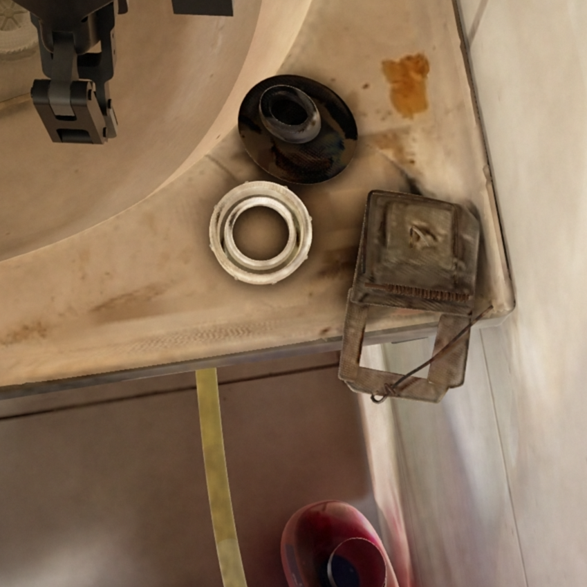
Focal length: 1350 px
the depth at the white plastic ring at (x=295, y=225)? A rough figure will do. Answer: 65 centimeters
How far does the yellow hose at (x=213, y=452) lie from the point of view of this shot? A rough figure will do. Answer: 108 centimeters
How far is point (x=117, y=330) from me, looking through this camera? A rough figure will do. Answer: 64 centimeters
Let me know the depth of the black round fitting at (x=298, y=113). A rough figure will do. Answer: 66 centimeters
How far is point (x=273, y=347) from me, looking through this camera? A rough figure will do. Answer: 63 centimeters
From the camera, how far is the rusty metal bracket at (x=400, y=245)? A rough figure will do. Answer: 64 centimeters
